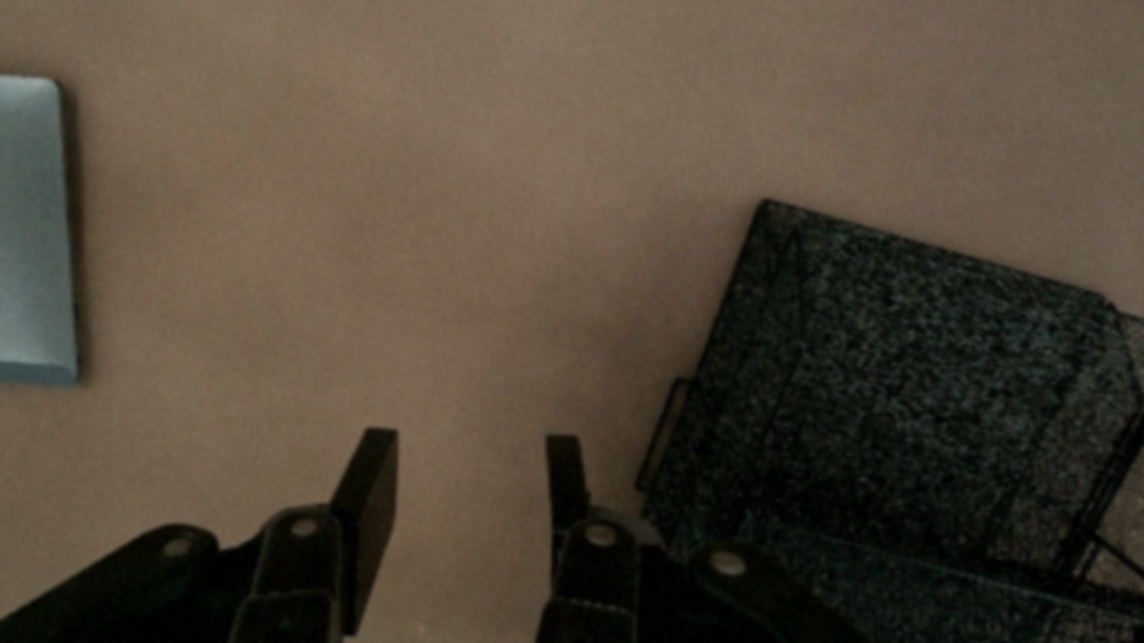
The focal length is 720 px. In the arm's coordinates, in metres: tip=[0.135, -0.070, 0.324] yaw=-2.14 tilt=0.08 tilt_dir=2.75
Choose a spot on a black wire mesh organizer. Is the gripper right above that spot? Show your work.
Black wire mesh organizer: at (1069, 598)
Where the gripper would land: (495, 197)
Gap right in the picture ≈ 0.289 m
Gap up in the picture ≈ -0.166 m
Picture right, in the arm's axes = (cos(yaw), sin(yaw)) = (cos(-2.14), sin(-2.14)) = (-0.539, -0.842)
Picture up, in the arm's axes = (-sin(yaw), cos(yaw)) = (0.842, -0.539)
Move = gap right × picture right + gap up × picture up = 0.289 × (-0.539, -0.842) + (-0.166) × (0.842, -0.539) = (-0.296, -0.154) m
Goal = tip + move = (0.135, -0.070) + (-0.296, -0.154) = (-0.161, -0.224) m
Length of the move = √((-0.296)² + (-0.154)²) = 0.334 m
Lined up (within 0.02 m)? 0.334 ≥ 0.02, so no
